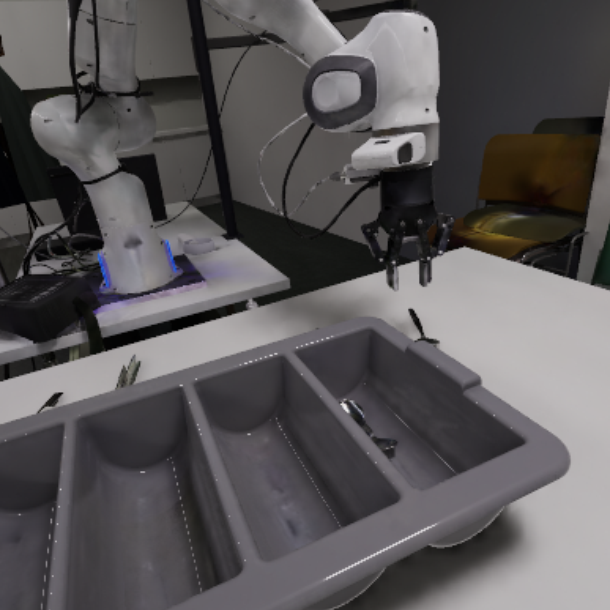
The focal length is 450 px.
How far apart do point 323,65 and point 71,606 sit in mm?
619

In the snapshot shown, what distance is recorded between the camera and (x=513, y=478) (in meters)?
0.33

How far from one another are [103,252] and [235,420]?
1.993 ft

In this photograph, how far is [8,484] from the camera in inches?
18.15

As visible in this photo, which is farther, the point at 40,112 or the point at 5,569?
the point at 40,112

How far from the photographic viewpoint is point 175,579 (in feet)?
1.27

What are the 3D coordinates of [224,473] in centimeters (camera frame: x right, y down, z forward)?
(-6.8, 14.4, 36.8)

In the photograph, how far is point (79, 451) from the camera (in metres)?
0.43

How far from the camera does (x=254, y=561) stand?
0.29 metres

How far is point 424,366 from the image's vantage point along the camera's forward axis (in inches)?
19.14

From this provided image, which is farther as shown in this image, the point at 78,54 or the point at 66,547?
the point at 78,54

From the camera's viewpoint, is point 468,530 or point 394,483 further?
point 468,530

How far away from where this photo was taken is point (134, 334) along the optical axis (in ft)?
4.53

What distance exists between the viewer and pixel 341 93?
591mm

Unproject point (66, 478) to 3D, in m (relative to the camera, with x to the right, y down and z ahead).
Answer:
(-0.208, 0.154, 0.383)

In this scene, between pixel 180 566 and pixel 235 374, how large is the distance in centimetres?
20.7

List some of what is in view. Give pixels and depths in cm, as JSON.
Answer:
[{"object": "grey cutlery holder", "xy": [193, 479], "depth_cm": 47.3}, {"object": "black box", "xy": [49, 305], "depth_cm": 81.8}]

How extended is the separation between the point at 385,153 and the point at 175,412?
0.40 m
